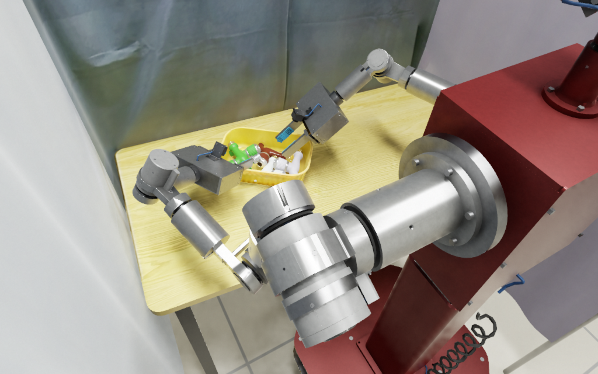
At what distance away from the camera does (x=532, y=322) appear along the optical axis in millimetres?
1214

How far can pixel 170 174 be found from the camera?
690 millimetres

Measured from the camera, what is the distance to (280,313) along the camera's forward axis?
1559 millimetres

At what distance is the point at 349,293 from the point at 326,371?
88.0cm

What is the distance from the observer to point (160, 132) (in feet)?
3.64

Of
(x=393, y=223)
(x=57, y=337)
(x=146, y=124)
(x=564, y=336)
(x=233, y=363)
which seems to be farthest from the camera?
(x=233, y=363)

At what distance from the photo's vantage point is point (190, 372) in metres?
1.40

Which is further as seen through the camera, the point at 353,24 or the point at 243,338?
the point at 243,338

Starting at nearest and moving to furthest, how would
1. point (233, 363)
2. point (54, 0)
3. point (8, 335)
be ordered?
1. point (8, 335)
2. point (54, 0)
3. point (233, 363)

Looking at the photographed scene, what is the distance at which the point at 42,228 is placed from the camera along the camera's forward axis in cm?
32.9

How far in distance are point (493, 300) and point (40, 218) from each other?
1728 millimetres

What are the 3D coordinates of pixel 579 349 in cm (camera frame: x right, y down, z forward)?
(109.9, 63.5, 151.5)

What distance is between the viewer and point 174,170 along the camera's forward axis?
0.68m

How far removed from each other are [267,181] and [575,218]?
2.185ft

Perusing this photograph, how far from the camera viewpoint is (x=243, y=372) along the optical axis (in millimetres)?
1410

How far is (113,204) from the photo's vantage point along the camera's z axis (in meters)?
0.84

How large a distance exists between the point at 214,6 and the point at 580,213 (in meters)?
0.83

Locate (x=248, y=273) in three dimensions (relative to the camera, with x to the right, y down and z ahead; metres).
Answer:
(-0.085, 0.145, 0.649)

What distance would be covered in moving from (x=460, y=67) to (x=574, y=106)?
0.79 m

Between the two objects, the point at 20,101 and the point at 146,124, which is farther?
the point at 146,124

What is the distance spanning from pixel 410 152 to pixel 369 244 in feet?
0.52

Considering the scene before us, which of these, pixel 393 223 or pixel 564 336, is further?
pixel 564 336

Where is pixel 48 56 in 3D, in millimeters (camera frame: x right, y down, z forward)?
(-437, -226, 674)
